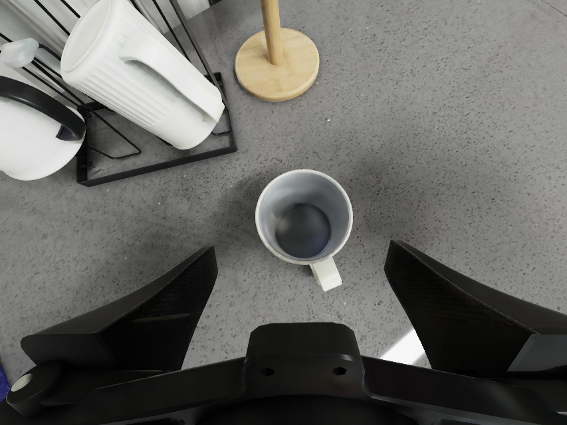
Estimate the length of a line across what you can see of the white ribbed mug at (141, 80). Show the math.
True span ~ 7.3 cm
Edge pixels: (121, 115), (166, 39)
Apparent span = sqrt((166 - 121)**2 + (115 - 39)**2) = 88 px
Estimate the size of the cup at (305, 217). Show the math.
True span ~ 8.1 cm
Edge pixels: (264, 187), (342, 245)
Apparent span = sqrt((342 - 264)**2 + (245 - 187)**2) = 97 px
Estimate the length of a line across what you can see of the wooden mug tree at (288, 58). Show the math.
True span ~ 12.7 cm
Edge pixels: (246, 40), (318, 71)
Apparent span = sqrt((318 - 246)**2 + (71 - 40)**2) = 78 px
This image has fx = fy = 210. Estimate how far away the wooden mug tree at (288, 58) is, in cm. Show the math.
Depth = focal length * true span / apparent span = 210 * 12.7 / 78 = 34.2 cm
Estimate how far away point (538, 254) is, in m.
0.246
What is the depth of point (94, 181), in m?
0.288
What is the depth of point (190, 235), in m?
0.274
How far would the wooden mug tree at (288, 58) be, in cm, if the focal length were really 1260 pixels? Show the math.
Depth = focal length * true span / apparent span = 1260 * 12.7 / 78 = 205.2 cm
